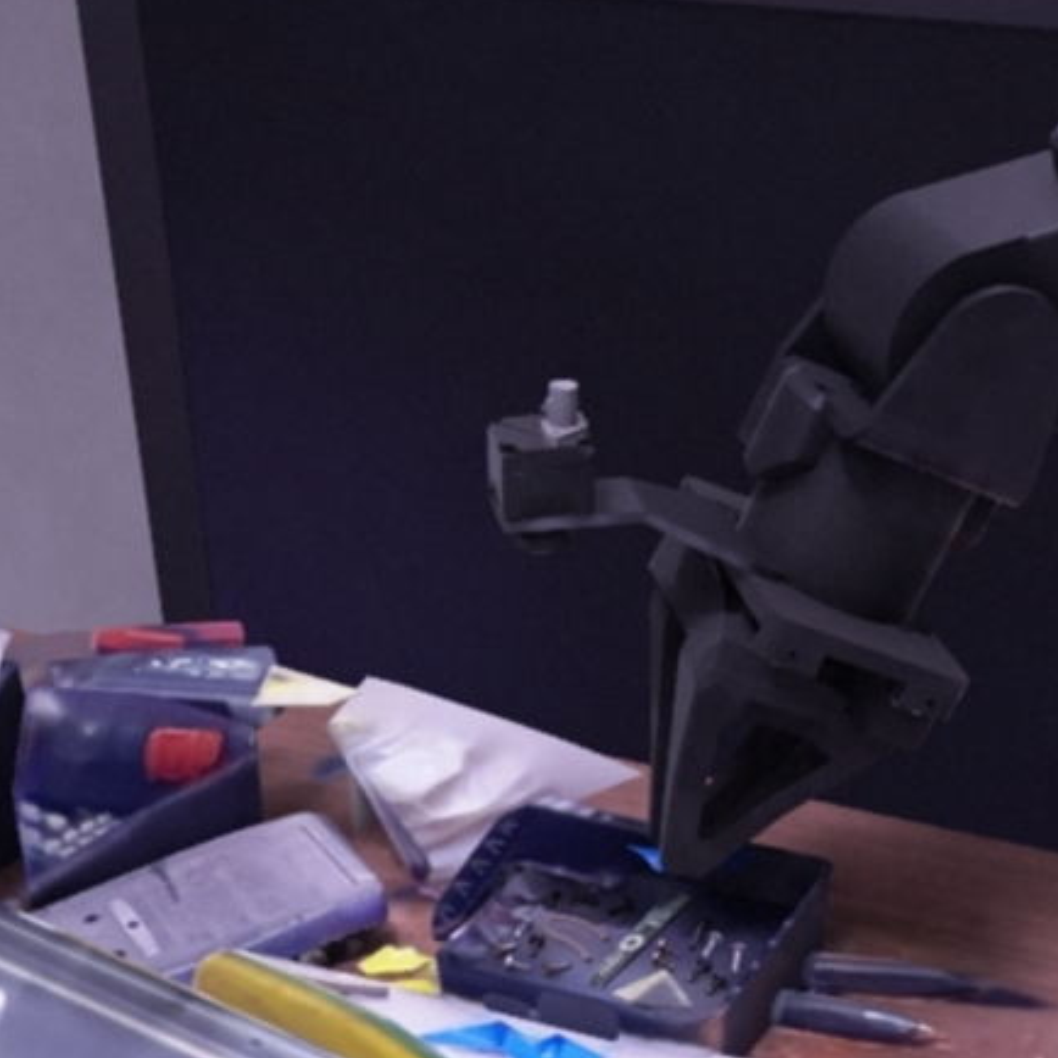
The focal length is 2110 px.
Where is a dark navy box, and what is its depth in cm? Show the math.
Pixel: (171, 798)
Edge pixels: (14, 802), (258, 760)
Span in pixels = √((258 − 14)² + (802 − 760)²) = 248 px
Physical span ≈ 7.9 cm
Depth = focal length × physical span / span in pixels = 2110 × 7.9 / 248 = 67.2 cm
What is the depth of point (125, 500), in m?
1.51
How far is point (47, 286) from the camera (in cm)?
139.3
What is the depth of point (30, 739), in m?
0.69
